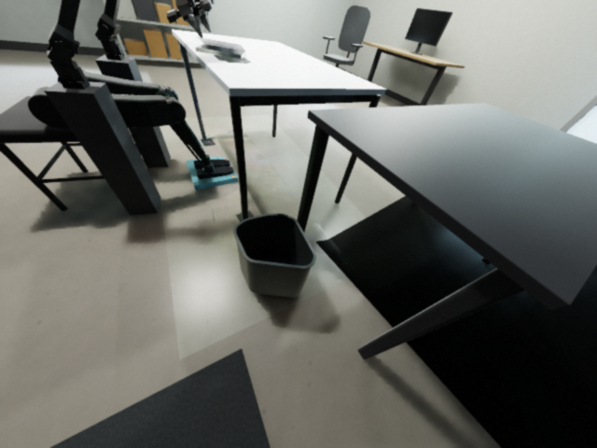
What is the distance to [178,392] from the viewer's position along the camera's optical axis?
0.679m

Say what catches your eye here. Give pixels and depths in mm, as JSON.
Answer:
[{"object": "white book", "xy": [223, 47], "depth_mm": 1052}, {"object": "teal slab", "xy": [216, 180], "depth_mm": 1421}, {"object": "dark bin", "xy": [279, 256], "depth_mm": 1103}]

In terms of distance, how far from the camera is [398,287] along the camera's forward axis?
3.551 ft

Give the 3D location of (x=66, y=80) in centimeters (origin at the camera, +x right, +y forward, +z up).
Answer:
(-85.2, 72.4, 52.6)

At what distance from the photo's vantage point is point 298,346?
827mm

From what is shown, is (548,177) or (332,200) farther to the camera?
(332,200)

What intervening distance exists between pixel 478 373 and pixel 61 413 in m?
1.539

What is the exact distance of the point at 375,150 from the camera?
499 millimetres

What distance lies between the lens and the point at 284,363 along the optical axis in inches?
30.77

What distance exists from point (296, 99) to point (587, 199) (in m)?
0.910

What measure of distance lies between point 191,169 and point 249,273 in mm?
1069

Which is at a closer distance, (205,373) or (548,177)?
(548,177)

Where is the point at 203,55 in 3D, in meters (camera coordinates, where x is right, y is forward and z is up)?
(-0.441, 0.918, 0.785)

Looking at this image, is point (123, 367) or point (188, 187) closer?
point (123, 367)

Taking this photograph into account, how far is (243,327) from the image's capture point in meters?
0.848

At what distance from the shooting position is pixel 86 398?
645 mm

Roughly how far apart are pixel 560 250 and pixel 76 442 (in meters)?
1.271

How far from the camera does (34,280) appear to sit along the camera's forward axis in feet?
2.809
